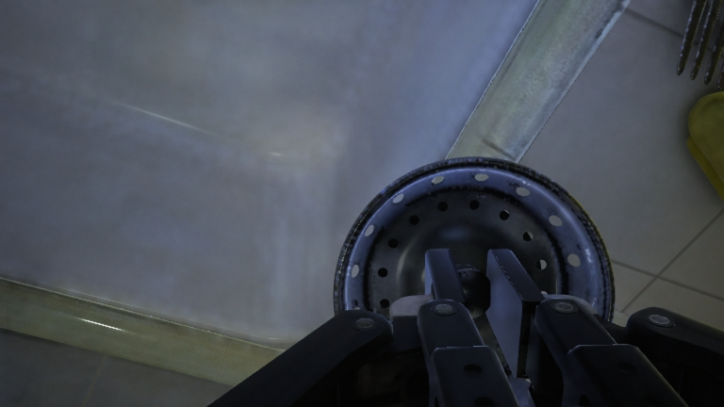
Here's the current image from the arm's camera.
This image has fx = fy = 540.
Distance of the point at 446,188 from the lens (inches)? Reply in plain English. The point at 446,188 lies at roughly 6.9 inches from the camera.
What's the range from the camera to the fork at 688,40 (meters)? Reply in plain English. Relative to the camera, the fork at 688,40 sits at a depth of 0.194 meters.
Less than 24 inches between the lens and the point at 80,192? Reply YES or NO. YES
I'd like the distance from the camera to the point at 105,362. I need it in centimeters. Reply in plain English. The range from the camera to the point at 105,362 is 32.8 centimeters.
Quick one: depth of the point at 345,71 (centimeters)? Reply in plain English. In camera coordinates, the point at 345,71 has a depth of 41.2 centimeters.
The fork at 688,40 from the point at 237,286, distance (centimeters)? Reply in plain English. The distance of the fork at 688,40 from the point at 237,286 is about 28.9 centimeters.
